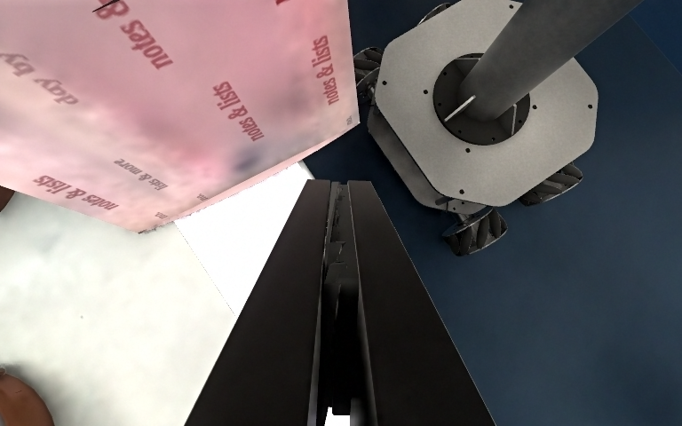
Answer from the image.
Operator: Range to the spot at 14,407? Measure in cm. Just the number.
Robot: 19.9
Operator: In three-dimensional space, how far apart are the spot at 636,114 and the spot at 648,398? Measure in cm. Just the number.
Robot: 101.7
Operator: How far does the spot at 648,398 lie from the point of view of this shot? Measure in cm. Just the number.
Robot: 93.6
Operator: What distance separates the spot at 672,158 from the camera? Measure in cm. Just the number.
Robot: 105.0
